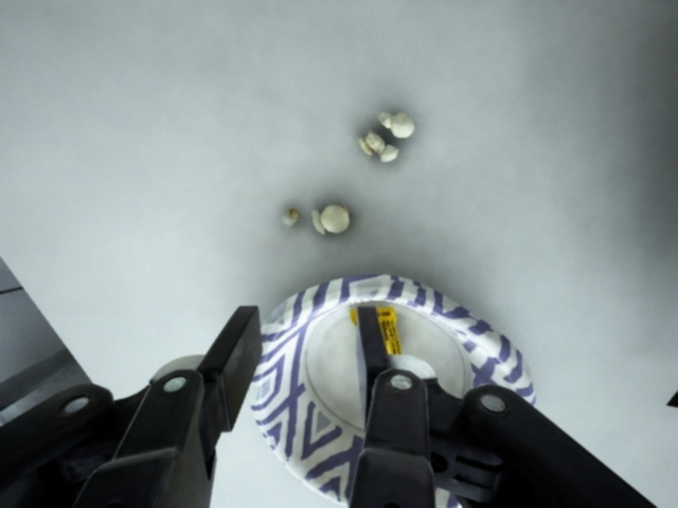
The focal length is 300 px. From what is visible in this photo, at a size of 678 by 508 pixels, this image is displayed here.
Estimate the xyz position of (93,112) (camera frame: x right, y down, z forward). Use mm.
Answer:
(-149, -86, 184)

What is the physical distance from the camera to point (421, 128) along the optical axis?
0.15 metres

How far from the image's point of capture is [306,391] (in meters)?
0.20

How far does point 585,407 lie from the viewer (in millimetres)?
174

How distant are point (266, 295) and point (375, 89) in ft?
0.44

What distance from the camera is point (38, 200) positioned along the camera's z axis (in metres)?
0.21

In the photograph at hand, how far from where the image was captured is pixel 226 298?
0.20 m

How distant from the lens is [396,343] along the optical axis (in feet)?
0.56

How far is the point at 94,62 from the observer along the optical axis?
0.17m

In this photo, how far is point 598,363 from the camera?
166mm

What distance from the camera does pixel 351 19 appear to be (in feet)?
0.47

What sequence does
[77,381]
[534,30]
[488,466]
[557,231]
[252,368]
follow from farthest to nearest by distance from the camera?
[77,381] > [557,231] > [534,30] > [252,368] > [488,466]

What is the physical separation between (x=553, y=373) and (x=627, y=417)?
4.8 cm

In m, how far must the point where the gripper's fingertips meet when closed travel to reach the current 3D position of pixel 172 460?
0.07

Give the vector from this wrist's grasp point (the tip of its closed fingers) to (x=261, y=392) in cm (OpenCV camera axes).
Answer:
(-3.2, 5.0, 5.5)

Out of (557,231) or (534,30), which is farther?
(557,231)

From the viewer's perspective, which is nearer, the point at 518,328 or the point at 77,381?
the point at 518,328

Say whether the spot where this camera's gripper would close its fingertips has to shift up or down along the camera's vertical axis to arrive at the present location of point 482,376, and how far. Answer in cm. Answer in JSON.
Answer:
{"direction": "down", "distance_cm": 3.8}

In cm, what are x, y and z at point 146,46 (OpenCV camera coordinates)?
(-10.5, -11.4, 16.6)

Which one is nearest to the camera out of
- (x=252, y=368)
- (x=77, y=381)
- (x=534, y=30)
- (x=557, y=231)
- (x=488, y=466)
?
(x=488, y=466)

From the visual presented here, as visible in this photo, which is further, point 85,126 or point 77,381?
point 77,381

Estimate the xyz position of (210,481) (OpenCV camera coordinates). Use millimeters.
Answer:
(-30, 53, 71)

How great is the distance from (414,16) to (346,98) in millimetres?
45

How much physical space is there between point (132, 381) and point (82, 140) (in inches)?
7.23

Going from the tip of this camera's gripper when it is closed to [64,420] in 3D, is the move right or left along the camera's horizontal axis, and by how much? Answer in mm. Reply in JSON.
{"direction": "left", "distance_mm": 43}

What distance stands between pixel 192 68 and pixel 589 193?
0.21m

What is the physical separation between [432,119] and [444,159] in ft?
0.07
